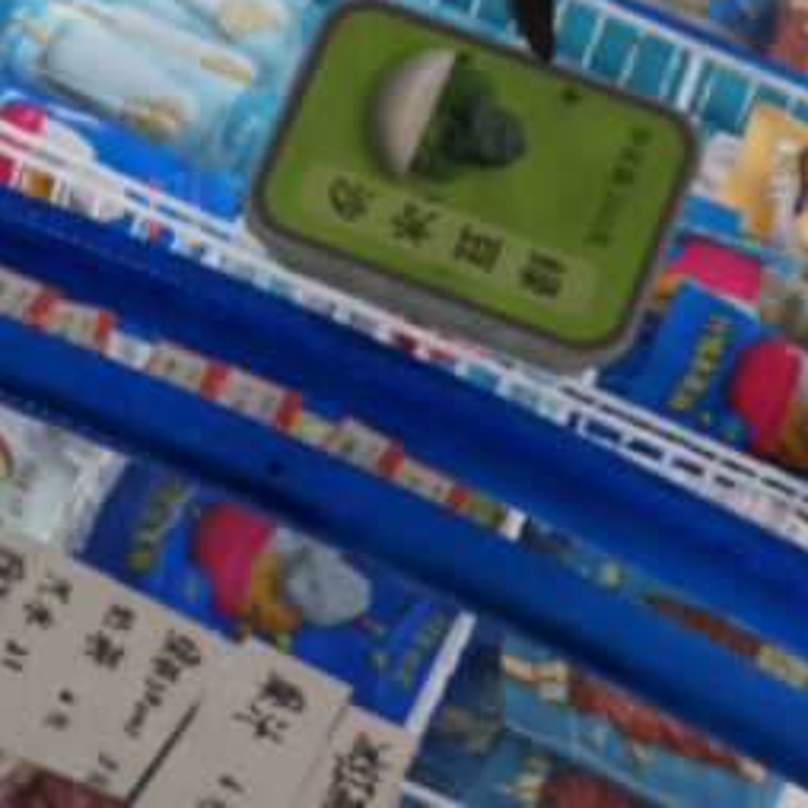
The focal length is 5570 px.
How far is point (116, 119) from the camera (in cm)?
292.4
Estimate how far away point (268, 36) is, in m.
2.996
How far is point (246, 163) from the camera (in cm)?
293.0
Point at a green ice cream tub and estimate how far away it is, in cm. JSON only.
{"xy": [558, 271], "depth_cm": 244.5}
